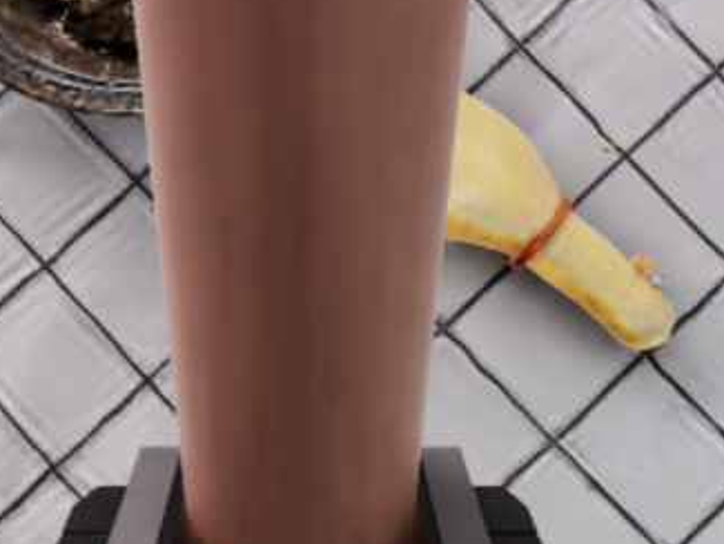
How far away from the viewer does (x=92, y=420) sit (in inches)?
12.86

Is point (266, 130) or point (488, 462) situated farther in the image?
point (488, 462)

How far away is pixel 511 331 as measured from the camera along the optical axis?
336 millimetres

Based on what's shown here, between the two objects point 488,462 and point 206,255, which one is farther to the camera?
point 488,462

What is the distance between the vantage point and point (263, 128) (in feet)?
0.259

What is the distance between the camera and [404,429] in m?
0.107

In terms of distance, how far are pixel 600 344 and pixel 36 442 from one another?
0.564 feet

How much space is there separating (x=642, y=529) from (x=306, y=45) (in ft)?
0.939

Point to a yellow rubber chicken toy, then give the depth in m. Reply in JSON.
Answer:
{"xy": [484, 172], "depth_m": 0.308}

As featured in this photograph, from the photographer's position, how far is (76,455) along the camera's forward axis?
32.5 centimetres

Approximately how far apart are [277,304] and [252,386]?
0.010 metres

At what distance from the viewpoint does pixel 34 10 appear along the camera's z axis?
1.076 ft

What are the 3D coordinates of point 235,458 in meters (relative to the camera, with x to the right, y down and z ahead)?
(-0.012, 0.018, 0.104)

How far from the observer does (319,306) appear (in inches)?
3.54

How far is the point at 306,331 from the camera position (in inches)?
3.60

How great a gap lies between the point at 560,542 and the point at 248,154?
0.273 metres

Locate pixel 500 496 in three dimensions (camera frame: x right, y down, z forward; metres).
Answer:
(0.016, 0.027, 0.132)

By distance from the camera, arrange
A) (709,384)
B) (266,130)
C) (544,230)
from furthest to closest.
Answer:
(709,384)
(544,230)
(266,130)
